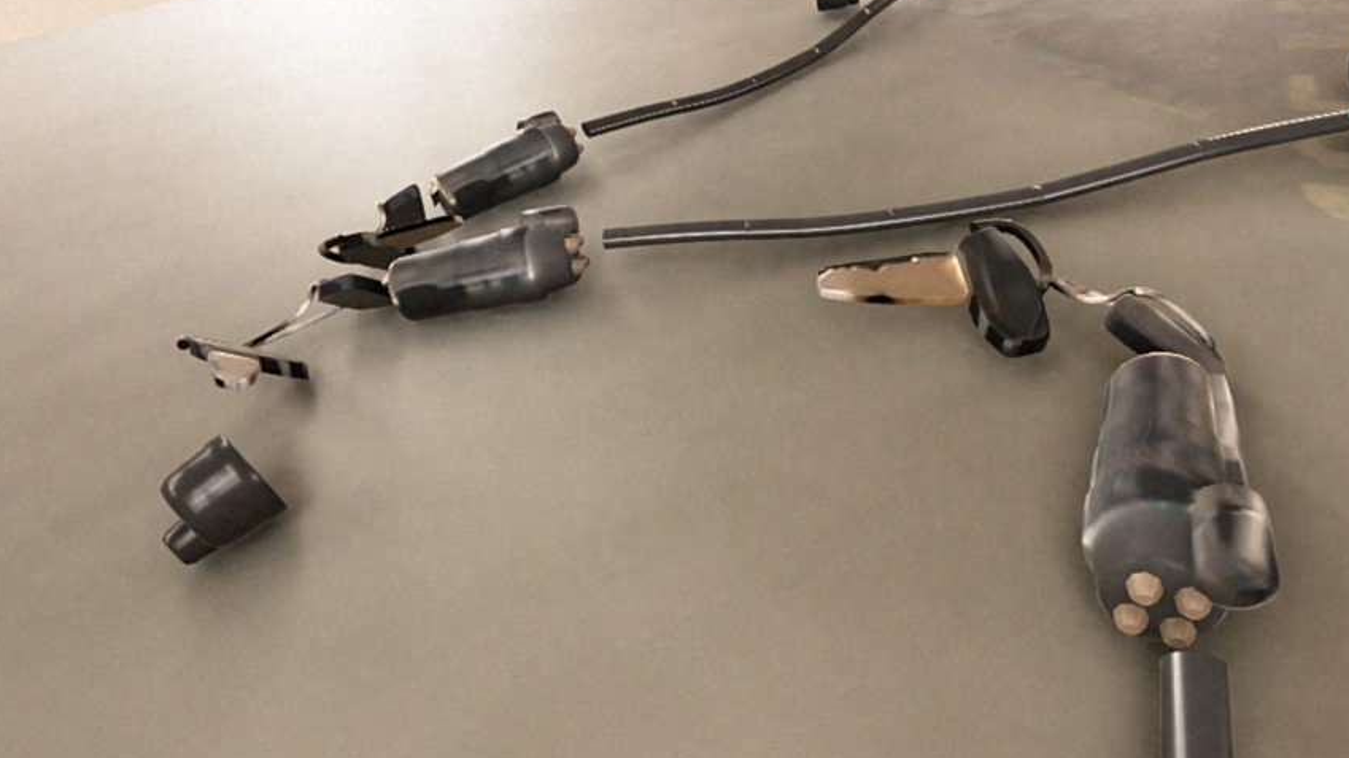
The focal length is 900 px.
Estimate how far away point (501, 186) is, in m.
0.291
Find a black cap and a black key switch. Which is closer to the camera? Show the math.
Black cap: pixel (213, 520), depth ≈ 16.5 cm
Black key switch: pixel (517, 178), depth ≈ 29.3 cm
Compare the depths: 16.5 < 29.3
Closer to the camera: black cap
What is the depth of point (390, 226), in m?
0.285
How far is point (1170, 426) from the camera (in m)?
0.127
